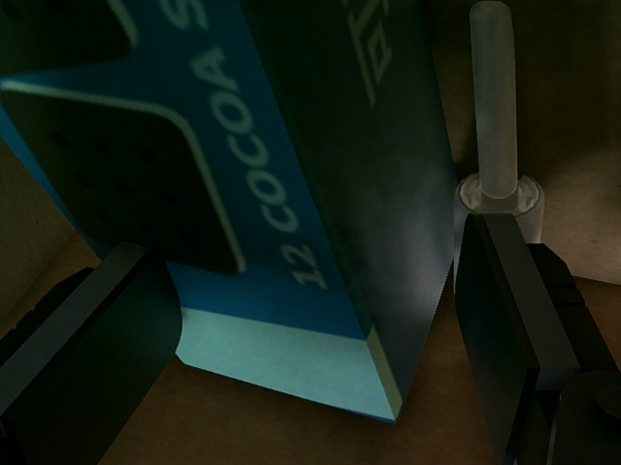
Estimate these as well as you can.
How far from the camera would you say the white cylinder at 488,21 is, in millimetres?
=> 104 mm
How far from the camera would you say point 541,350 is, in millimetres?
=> 88 mm
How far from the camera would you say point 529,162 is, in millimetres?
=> 127 mm
